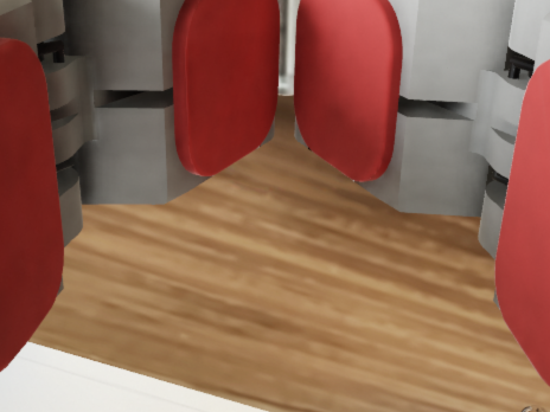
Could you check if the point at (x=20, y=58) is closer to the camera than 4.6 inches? Yes.
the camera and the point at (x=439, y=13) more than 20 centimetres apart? No.
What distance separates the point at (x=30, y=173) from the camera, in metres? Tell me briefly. In this image, the depth of the point at (x=30, y=173) is roughly 0.072 metres.
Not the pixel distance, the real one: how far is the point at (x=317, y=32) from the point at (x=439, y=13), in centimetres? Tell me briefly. The straight-line distance between the point at (x=317, y=32) and the point at (x=439, y=13) is 2.7 centimetres.
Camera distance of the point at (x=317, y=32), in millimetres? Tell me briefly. The z-distance from the camera to the point at (x=317, y=32) is 119 millimetres.
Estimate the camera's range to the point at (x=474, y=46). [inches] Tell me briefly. Measured from the camera, the point at (x=474, y=46) is 3.9 inches away.
